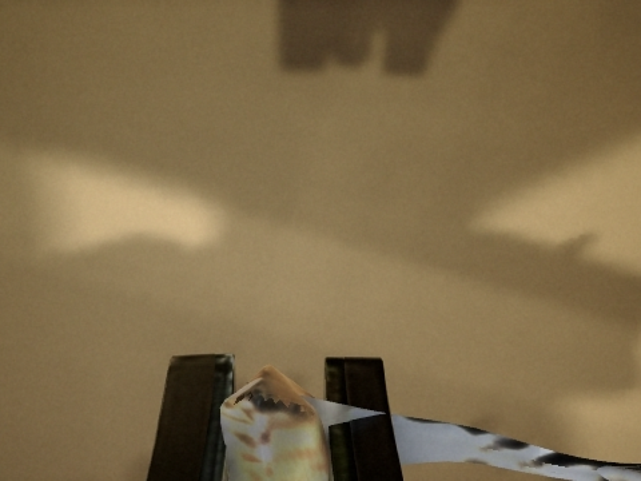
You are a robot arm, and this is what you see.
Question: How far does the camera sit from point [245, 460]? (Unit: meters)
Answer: 0.084 meters, roughly.

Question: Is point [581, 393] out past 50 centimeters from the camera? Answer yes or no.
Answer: No.

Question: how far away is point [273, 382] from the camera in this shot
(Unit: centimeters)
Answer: 8.3 centimeters, roughly.

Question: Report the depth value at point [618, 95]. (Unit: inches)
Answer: Roughly 6.2 inches.

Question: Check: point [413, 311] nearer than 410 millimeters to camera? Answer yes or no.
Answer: Yes.

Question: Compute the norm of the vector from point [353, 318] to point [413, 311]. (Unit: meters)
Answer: It's about 0.013 meters.

